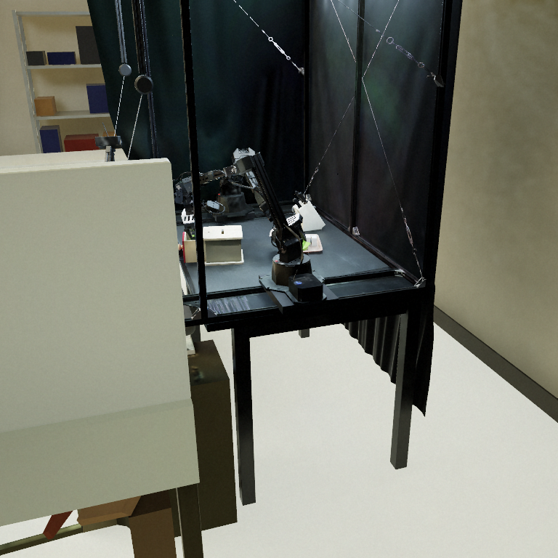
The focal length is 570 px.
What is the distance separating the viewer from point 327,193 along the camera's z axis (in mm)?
2730

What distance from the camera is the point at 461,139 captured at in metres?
2.92

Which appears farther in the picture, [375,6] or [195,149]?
[375,6]

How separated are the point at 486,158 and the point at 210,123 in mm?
1336

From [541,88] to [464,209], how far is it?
2.478ft

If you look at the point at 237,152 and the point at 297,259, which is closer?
the point at 297,259

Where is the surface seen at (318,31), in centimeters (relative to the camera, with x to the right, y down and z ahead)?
(17.8, -111.3, 258.4)

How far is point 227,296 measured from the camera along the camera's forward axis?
1911mm

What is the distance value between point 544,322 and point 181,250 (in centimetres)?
158.9

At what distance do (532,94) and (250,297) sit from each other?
1507mm

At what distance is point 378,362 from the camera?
8.025 feet

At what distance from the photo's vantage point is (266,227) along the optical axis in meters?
2.62

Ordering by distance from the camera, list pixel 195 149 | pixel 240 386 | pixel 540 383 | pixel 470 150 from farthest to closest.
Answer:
pixel 470 150
pixel 540 383
pixel 240 386
pixel 195 149

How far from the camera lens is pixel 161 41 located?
99.82 inches

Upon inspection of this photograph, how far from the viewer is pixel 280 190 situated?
2943 mm

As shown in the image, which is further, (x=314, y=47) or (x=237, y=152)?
(x=314, y=47)

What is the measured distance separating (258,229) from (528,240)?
3.925 feet

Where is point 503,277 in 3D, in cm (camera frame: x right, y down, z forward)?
(106.7, -0.9, 273.5)

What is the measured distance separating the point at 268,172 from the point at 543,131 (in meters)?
1.26

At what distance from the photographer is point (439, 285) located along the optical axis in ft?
10.81

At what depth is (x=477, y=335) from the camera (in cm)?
299.2

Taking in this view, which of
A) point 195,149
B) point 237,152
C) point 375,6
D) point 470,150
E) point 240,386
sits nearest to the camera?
point 195,149

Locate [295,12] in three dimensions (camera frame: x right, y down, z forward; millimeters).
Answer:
(75, -1227, 2648)
